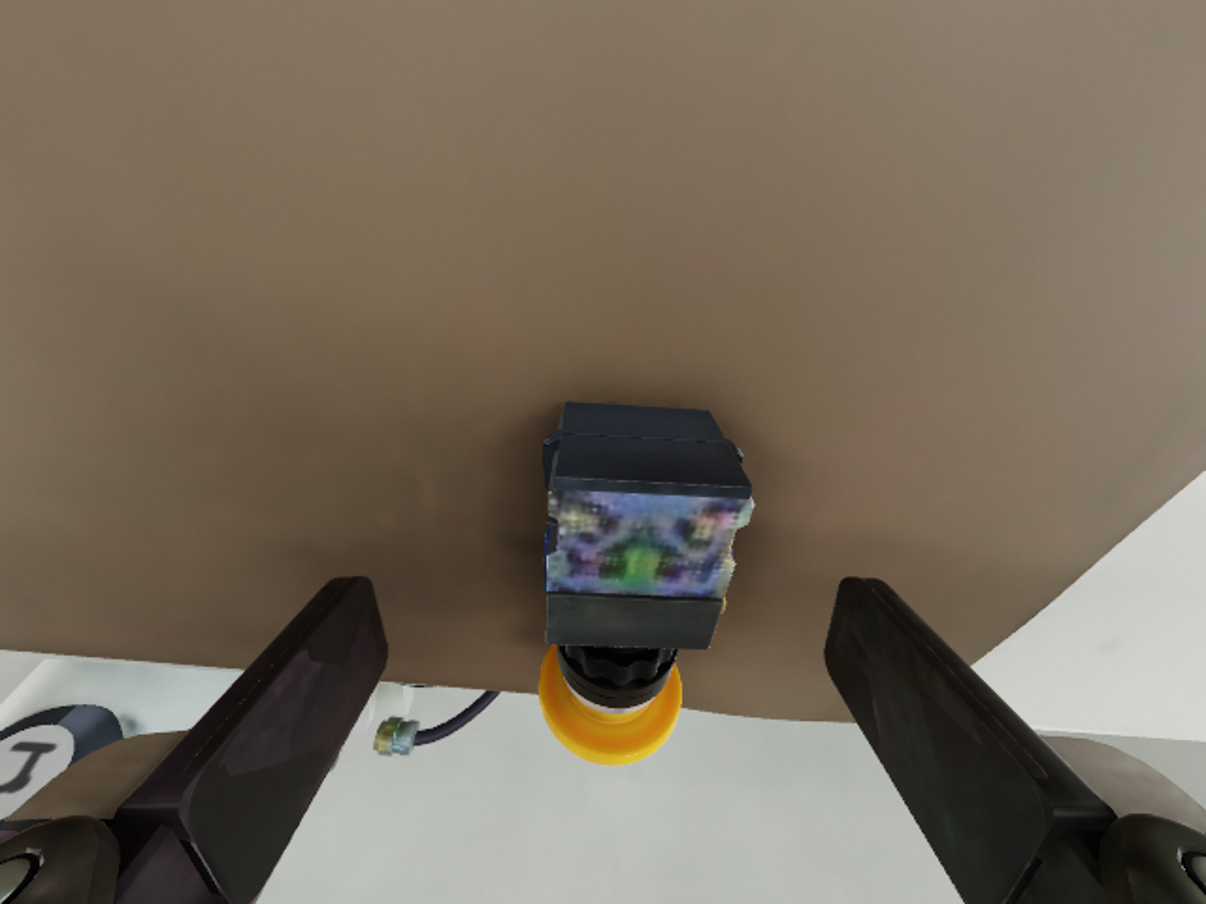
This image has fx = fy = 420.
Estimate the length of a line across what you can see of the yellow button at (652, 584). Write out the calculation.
Real size ≈ 3.2 cm
Opposite edges: (544, 583), (726, 586)
Size in the image = √((726 - 544)² + (586 - 583)²) = 182 px
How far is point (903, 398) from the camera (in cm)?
8.7
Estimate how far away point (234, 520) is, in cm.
10.4
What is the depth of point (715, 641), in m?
0.136
